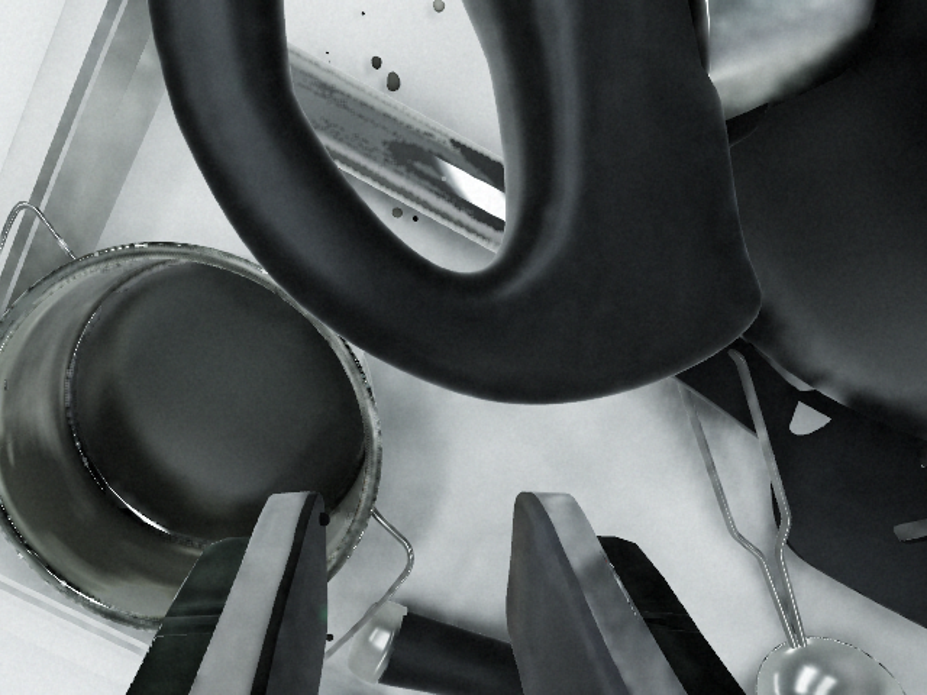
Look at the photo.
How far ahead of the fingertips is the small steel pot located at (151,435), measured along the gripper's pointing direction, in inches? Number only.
3.7

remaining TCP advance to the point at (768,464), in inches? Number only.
3.2

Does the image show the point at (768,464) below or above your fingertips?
above

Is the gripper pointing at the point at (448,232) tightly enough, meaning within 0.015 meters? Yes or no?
no

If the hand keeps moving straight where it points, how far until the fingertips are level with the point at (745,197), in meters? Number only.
0.034

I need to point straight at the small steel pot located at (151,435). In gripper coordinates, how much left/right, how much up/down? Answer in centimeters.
7.5 left, 2.6 down

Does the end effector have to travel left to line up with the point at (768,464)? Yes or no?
no

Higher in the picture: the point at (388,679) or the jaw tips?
the jaw tips

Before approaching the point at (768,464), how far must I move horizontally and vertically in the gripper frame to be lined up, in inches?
4.0 right, 1.2 down

